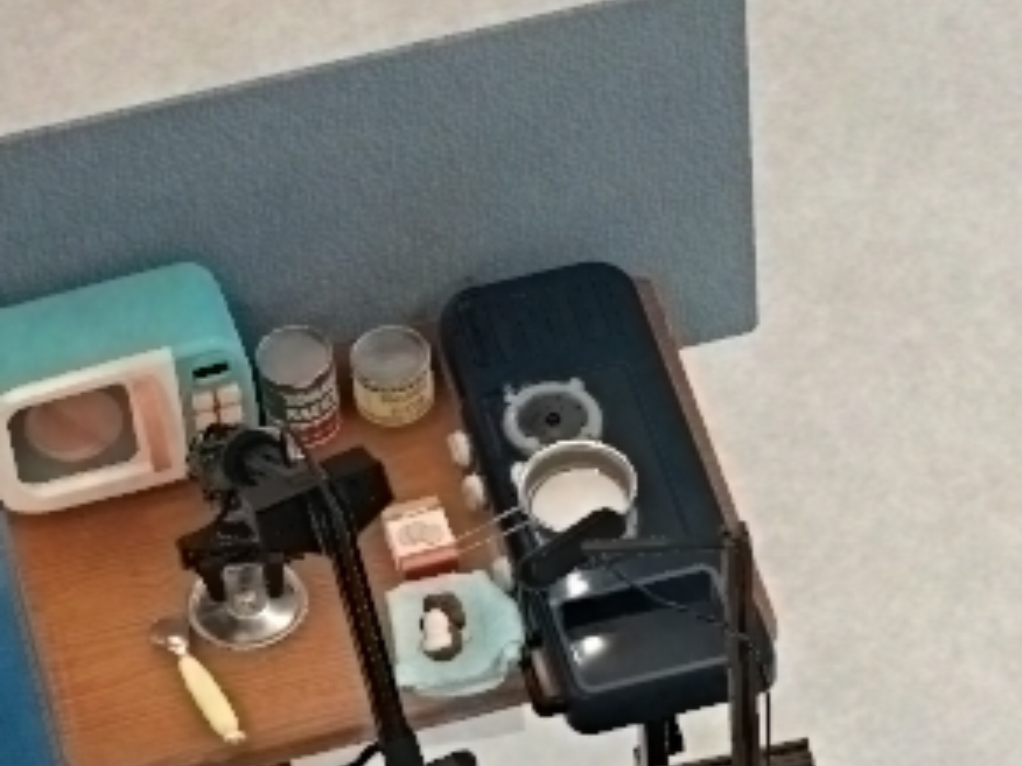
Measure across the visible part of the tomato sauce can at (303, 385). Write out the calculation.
Real span ~ 6.1 cm
Edge pixels: (262, 391), (335, 382)
Apparent span = sqrt((335 - 262)**2 + (391 - 382)**2) = 74 px
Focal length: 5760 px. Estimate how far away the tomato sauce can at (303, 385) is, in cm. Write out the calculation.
Distance = focal length * real span / apparent span = 5760 * 6.1 / 74 = 474.8 cm
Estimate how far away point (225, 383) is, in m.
4.733
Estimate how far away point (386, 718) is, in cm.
438.6
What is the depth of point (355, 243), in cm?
482.6
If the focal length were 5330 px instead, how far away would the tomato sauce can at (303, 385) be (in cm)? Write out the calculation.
Distance = focal length * real span / apparent span = 5330 * 6.1 / 74 = 439.4 cm
